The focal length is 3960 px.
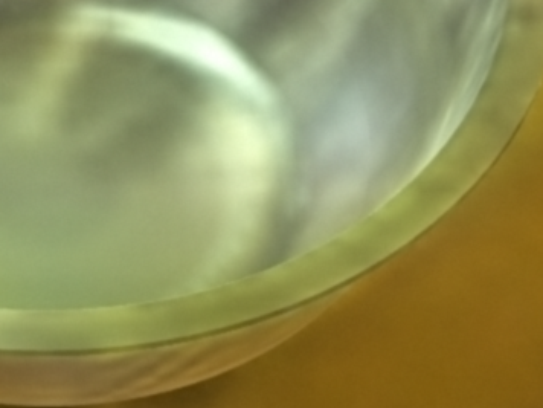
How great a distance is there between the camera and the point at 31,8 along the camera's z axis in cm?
59.7

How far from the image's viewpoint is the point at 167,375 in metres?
0.524

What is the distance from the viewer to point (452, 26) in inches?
21.85

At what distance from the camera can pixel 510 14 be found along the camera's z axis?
53.0 cm

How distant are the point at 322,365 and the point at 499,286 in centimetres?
3.0

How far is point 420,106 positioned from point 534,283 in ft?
0.106

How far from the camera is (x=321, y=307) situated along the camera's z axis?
1.748 ft

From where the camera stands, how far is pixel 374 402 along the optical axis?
0.557 meters

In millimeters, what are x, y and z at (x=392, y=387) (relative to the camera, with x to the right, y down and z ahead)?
(17, 26, 559)

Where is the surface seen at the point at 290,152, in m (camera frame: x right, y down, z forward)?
(0.003, -0.008, 0.580)

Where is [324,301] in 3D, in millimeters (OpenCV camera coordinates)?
(7, 13, 530)

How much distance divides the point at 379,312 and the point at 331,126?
2.9cm

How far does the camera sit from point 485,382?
56.0cm

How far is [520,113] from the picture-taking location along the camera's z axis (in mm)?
518

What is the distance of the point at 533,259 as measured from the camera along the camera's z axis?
575 millimetres
